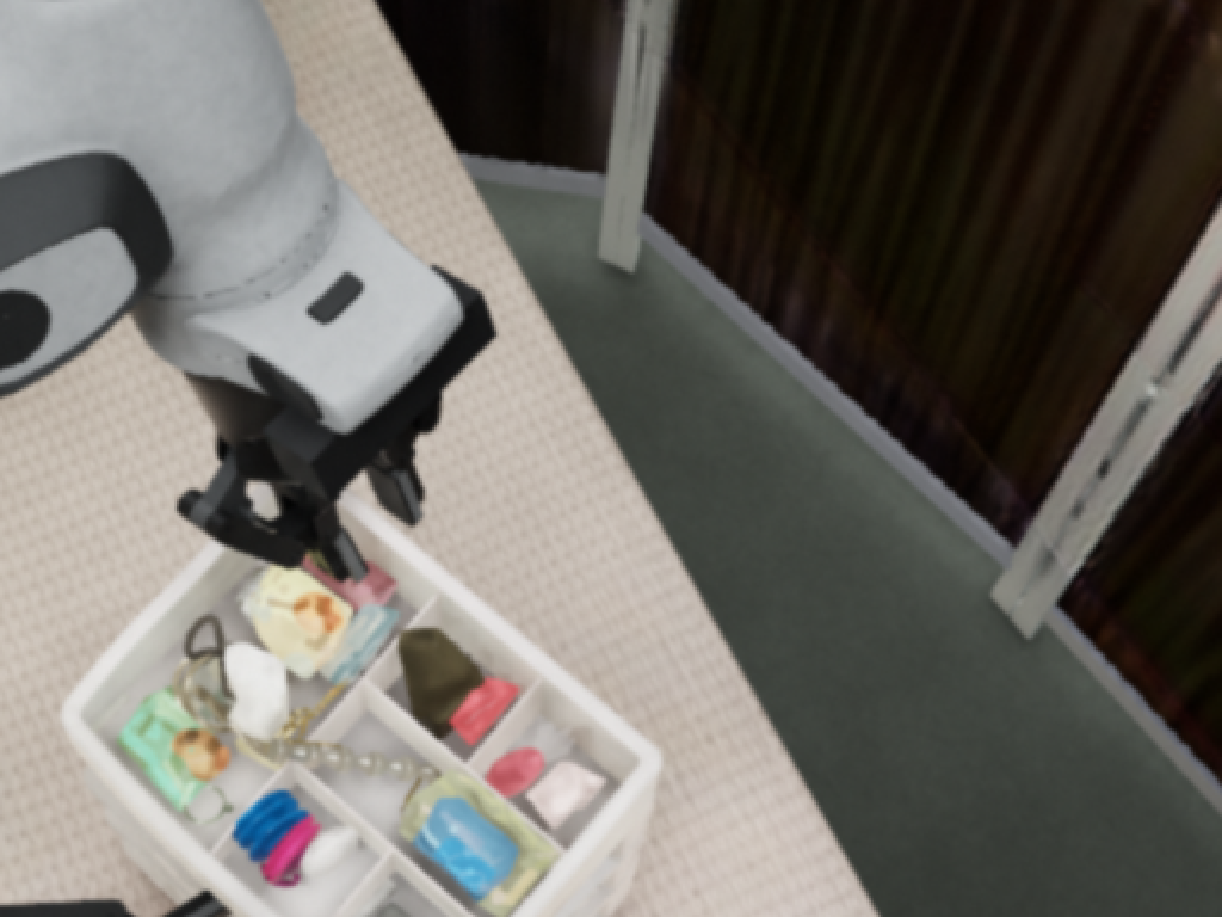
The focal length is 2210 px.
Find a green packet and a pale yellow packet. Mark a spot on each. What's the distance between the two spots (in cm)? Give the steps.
Green packet: pixel (187, 760), depth: about 94.1 cm
Pale yellow packet: pixel (280, 600), depth: about 95.5 cm
Difference across the image: about 7.7 cm
Depth difference = 95.5 - 94.1 = 1.4 cm
Total distance = sqrt(difference across the image^2 + depth difference^2) = sqrt(7.7^2 + 1.4^2) = 7.8 cm
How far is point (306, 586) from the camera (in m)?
0.957
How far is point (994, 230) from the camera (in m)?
1.545
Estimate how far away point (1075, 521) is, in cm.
173.9
